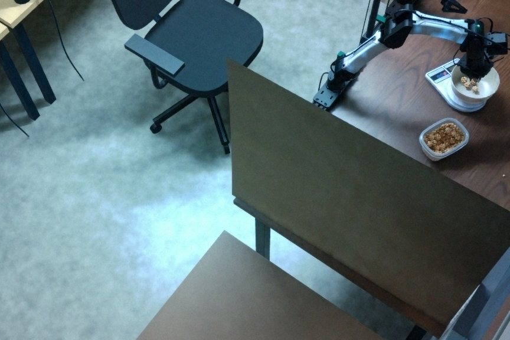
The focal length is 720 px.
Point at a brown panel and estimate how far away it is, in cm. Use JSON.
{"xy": [328, 200], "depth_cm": 211.4}
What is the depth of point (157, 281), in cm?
316.6
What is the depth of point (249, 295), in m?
2.34
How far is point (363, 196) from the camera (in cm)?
196.2
